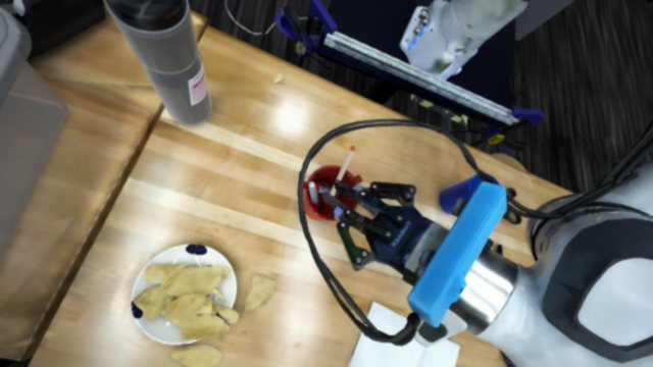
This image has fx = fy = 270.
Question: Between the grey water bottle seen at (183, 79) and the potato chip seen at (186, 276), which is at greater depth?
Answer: potato chip

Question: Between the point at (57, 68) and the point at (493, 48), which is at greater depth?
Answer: point at (493, 48)

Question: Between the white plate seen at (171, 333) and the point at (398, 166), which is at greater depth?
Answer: point at (398, 166)

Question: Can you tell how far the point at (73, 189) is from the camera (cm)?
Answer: 39.6

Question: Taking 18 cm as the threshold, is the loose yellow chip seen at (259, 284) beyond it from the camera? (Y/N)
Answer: Y

